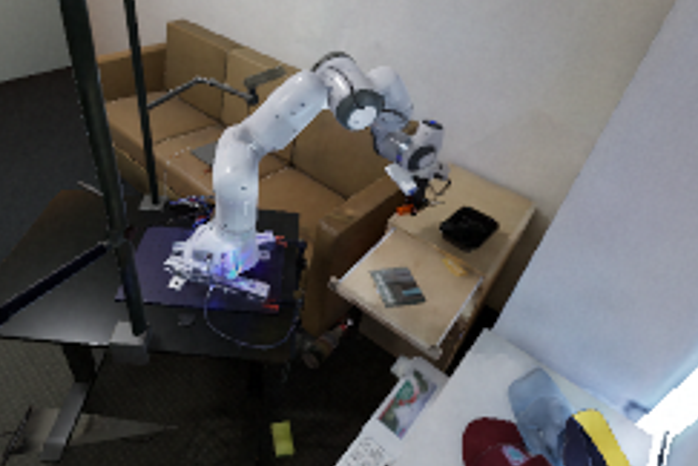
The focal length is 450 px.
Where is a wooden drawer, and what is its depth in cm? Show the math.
Pixel: (440, 297)
Edge pixels: (362, 260), (456, 316)
Apparent span = sqrt((456 - 362)**2 + (316 - 260)**2) = 109 px
Physical span ~ 34.1 cm
Depth = focal length * physical span / apparent span = 450 * 34.1 / 109 = 140.8 cm
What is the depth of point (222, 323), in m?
1.22
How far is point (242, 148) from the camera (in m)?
1.10
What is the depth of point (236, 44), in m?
2.62
